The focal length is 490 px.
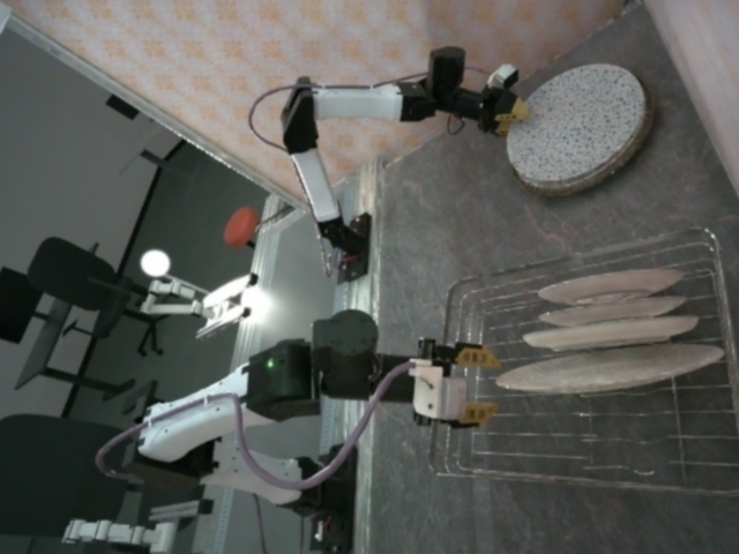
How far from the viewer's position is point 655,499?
0.585 metres

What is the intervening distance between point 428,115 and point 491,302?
1.350ft

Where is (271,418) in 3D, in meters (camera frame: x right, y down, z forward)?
(-0.113, 0.165, 0.575)

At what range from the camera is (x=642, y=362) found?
581mm

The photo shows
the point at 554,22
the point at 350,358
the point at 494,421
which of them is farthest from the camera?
the point at 554,22

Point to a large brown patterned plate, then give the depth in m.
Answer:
(543, 193), 0.886 m

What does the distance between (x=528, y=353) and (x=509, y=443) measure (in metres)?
0.148

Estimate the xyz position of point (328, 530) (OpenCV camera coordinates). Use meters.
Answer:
(-0.078, 0.488, 0.940)

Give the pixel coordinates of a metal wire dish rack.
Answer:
[733,371]

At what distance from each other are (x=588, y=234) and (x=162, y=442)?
71.2cm

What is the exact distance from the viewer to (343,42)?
1.140 m

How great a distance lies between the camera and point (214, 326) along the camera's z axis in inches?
66.19

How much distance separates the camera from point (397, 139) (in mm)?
1377

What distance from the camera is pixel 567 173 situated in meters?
0.850

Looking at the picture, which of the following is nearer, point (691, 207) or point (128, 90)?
point (691, 207)

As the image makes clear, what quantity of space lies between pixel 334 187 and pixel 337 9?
555 millimetres

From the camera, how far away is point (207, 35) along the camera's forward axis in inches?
45.26

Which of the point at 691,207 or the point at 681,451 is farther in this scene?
the point at 691,207

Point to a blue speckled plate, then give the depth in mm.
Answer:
[537, 146], 928 mm

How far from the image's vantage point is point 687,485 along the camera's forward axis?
56.7cm
